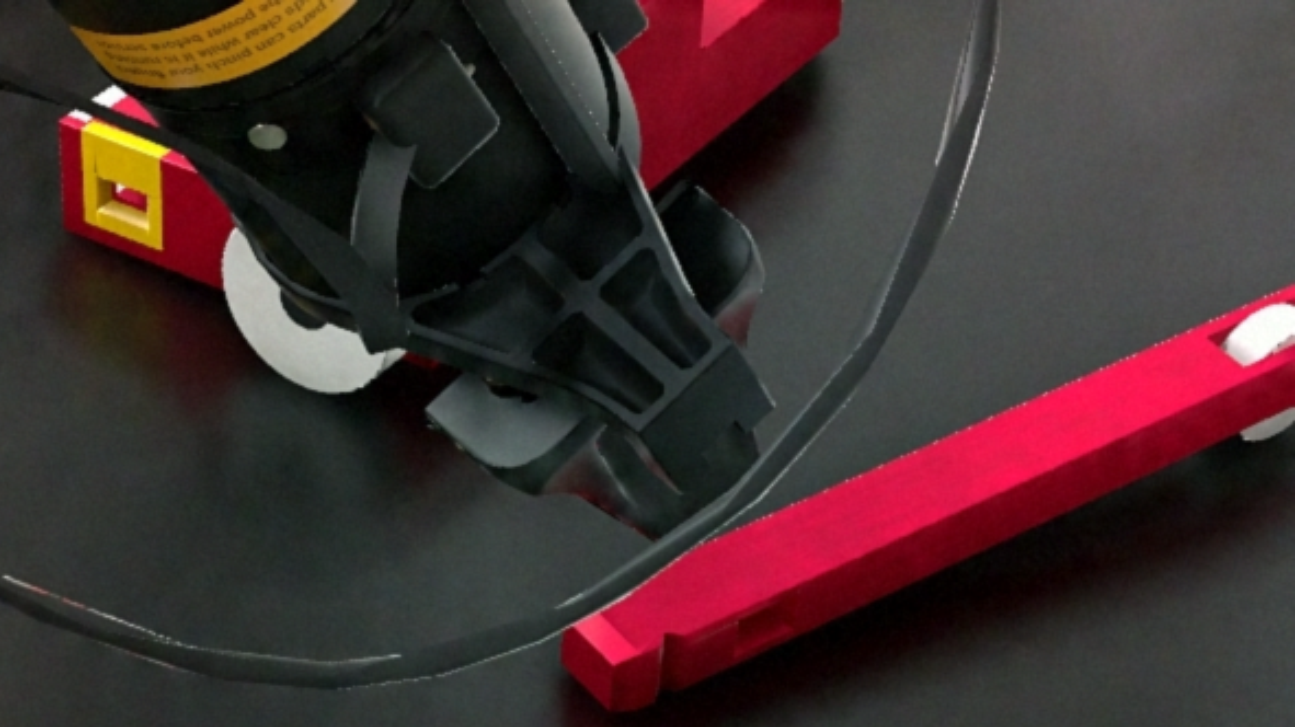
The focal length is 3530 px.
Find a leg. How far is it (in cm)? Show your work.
Location: (941, 502)
Edge pixels: (917, 451), (964, 557)
Size in the image = √((964 - 917)² + (557 - 451)²) = 116 px
Physical size ≈ 2.2 cm
Distance = focal length · physical size / size in the image = 3530 · 2.2 / 116 = 66.9 cm
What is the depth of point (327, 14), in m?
0.479
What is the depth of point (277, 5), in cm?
47.4
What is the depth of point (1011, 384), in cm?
72.5
